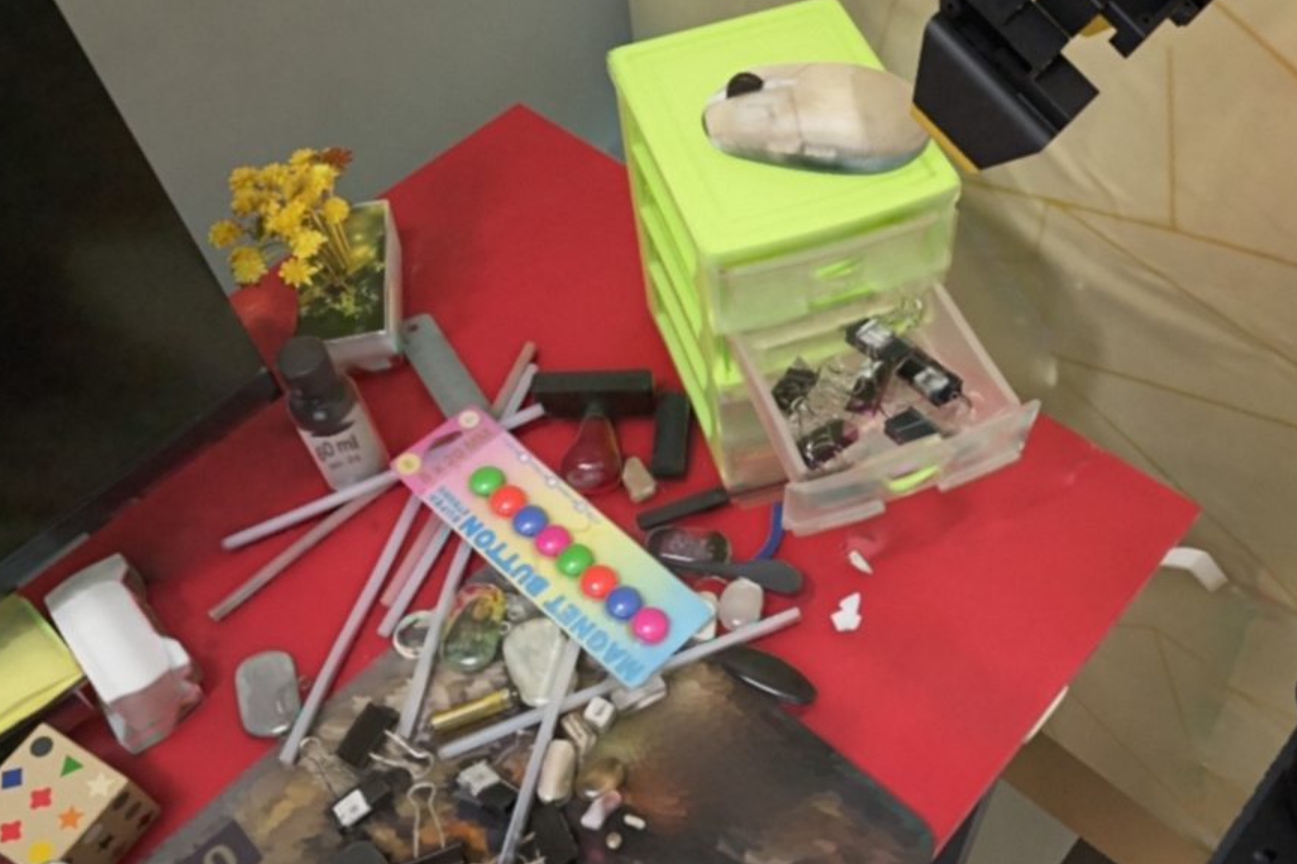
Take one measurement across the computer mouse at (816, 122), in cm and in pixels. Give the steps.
Physical span ≈ 5.7 cm
Endpoints: (816, 61), (816, 172)
Span in the image = 172 − 61 = 111 px
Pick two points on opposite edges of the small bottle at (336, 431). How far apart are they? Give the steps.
Physical span ≈ 3.9 cm
Endpoints: (307, 446), (370, 416)
Span in the image = √((370 − 307)² + (446 − 416)²) = 70 px
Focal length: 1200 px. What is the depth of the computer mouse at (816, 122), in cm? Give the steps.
Distance from the camera = focal length × physical span / span in the image = 1200 × 5.7 / 111 = 61.6 cm
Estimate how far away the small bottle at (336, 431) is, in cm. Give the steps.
Distance from the camera = focal length × physical span / span in the image = 1200 × 3.9 / 70 = 66.9 cm
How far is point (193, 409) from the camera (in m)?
0.627
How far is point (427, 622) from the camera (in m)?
0.685
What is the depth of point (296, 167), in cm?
66.8
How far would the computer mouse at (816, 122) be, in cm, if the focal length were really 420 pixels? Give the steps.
Distance from the camera = focal length × physical span / span in the image = 420 × 5.7 / 111 = 21.6 cm
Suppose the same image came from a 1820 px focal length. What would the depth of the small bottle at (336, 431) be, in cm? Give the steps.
Distance from the camera = focal length × physical span / span in the image = 1820 × 3.9 / 70 = 101.4 cm
